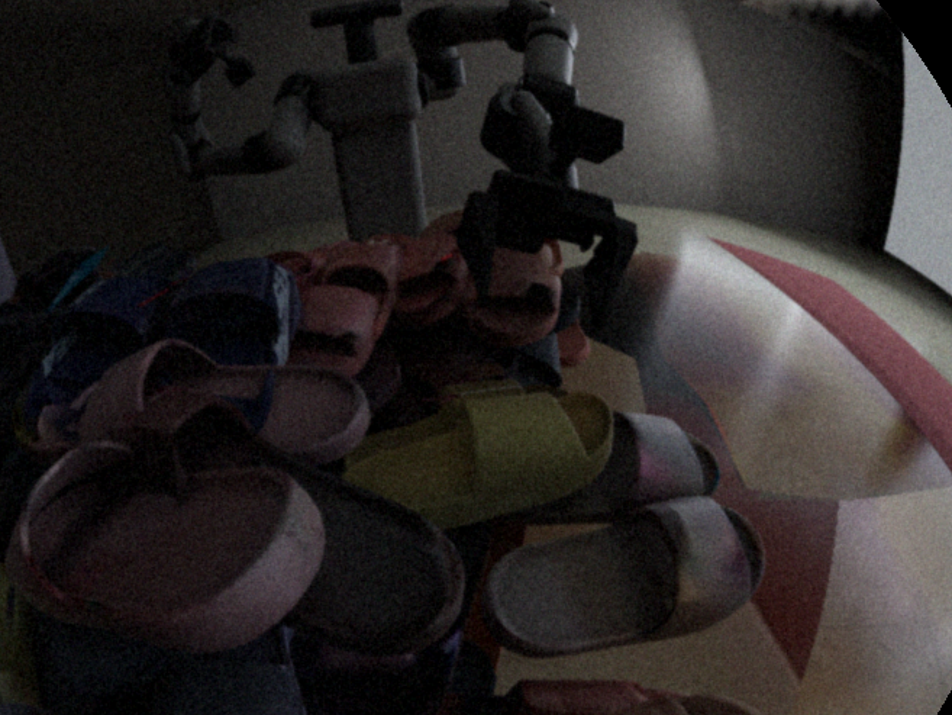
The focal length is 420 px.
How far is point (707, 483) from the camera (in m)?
0.339
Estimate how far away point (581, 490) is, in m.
0.345
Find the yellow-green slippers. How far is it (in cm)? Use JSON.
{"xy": [541, 443], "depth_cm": 28.1}
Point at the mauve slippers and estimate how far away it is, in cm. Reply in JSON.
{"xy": [149, 557], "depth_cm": 15.2}
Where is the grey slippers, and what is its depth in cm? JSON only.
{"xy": [694, 554], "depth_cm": 23.1}
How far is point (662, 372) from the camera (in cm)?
188.2
